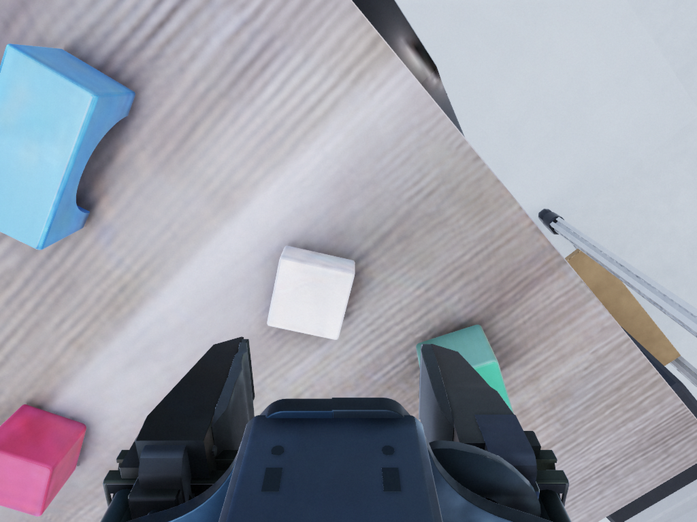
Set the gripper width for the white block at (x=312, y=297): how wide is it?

2.9 centimeters

